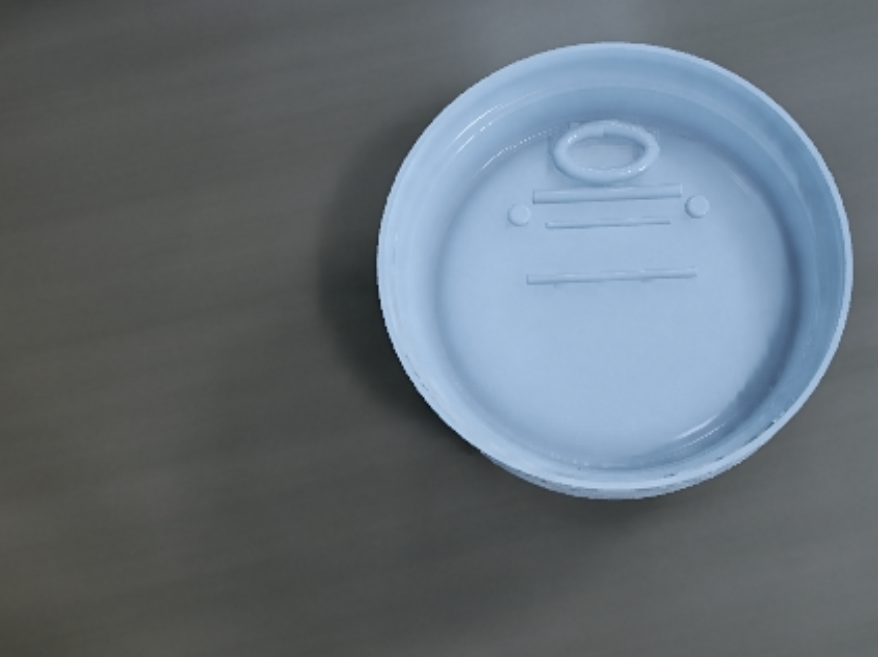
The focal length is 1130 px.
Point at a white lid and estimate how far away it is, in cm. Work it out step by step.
Pixel: (637, 319)
Opposite edges: (614, 43), (614, 490)
Span in pixels = 490 − 43 = 447 px
Physical span ≈ 8.3 cm
Distance = focal length × physical span ÷ span in pixels = 1130 × 8.3 ÷ 447 = 21.0 cm
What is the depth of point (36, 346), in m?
0.25
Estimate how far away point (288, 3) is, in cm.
27.7
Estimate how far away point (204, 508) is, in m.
0.24
